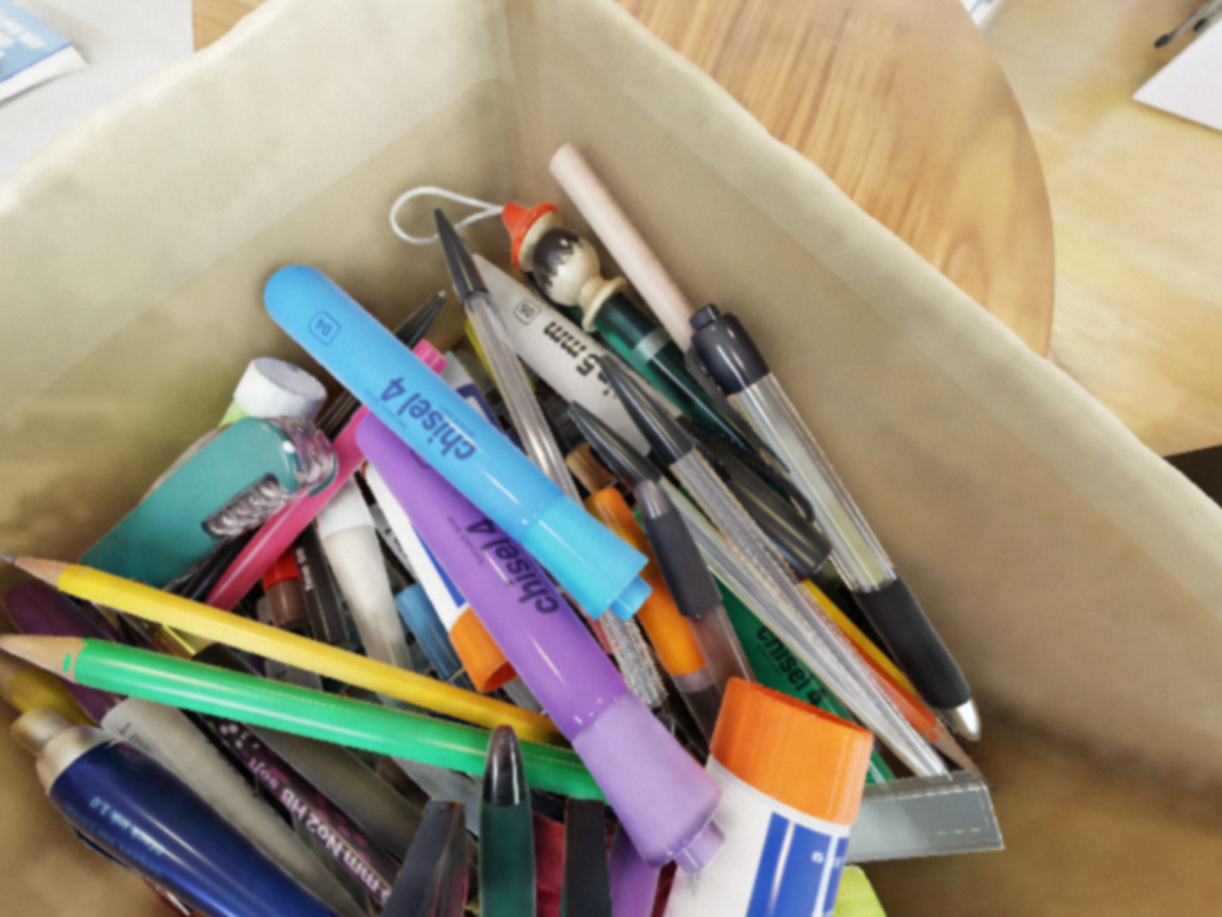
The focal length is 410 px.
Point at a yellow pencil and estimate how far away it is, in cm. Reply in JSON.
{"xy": [166, 609], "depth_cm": 9.4}
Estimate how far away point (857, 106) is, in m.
0.200
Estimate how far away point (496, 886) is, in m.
0.079
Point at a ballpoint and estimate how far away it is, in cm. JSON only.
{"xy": [94, 775], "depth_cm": 8.5}
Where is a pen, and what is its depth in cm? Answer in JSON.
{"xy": [746, 364], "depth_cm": 9.4}
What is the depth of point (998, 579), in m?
0.089
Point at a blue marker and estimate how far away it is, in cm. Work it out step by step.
Pixel: (466, 441)
Edge pixels: (385, 423), (432, 370)
Apparent size = √((432 − 385)² + (423 − 370)²) = 71 px
Physical size ≈ 1.7 cm
Depth = focal length × physical size / apparent size = 410 × 1.7 / 71 = 9.8 cm
